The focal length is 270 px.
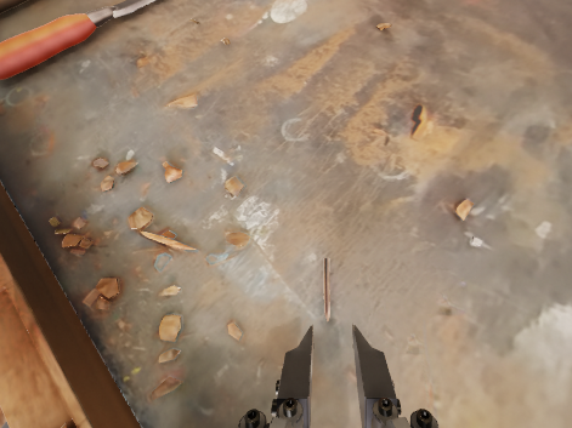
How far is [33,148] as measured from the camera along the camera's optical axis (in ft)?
0.93

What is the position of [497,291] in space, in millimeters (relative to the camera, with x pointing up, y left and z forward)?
(-60, -166, 193)

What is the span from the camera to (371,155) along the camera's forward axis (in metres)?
0.23

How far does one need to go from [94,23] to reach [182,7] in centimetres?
9.0

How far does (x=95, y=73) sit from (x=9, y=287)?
212 millimetres

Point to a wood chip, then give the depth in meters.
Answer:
[166,332], 0.220 meters

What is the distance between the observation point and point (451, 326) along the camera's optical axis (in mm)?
194

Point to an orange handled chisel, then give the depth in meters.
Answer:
(21, 49), 0.284 meters

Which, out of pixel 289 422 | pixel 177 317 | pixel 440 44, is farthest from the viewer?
pixel 440 44

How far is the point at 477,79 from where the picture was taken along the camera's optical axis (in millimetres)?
236

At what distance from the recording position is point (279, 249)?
22.6 cm

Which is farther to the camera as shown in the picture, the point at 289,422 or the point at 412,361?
the point at 412,361

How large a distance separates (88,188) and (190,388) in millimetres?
186

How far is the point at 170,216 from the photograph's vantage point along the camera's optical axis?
9.72 inches

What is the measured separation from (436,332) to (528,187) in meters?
0.15

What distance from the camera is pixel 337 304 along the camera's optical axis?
21.0cm

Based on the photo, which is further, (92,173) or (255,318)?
(92,173)

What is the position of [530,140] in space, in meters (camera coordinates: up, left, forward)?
(0.069, -0.231, 0.215)

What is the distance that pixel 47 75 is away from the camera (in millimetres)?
303
